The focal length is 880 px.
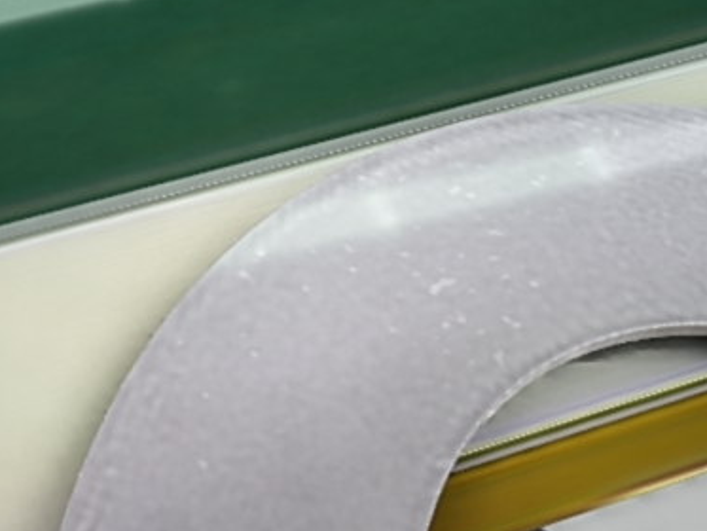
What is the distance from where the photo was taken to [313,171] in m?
0.164

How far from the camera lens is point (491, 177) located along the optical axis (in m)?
0.160

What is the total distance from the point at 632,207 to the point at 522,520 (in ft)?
0.186

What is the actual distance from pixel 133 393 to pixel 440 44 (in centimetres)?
10.1

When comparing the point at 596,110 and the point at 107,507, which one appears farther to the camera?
the point at 596,110

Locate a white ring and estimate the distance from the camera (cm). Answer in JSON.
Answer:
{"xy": [698, 217], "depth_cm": 16.1}

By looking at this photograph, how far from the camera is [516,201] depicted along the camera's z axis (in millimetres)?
158

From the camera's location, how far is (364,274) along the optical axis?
14.5cm

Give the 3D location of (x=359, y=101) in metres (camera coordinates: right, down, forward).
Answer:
(0.001, -0.033, 0.178)

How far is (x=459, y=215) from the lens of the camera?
0.507 ft

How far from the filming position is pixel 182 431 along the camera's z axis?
126mm

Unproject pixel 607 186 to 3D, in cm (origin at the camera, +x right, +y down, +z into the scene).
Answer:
(4.4, -1.4, 16.2)

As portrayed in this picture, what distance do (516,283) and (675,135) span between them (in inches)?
1.88

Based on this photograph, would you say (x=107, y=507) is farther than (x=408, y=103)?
No

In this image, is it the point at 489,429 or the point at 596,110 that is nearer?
the point at 489,429

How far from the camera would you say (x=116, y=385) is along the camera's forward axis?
14.1 cm

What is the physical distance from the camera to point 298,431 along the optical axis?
129mm

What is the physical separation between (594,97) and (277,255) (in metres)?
0.075
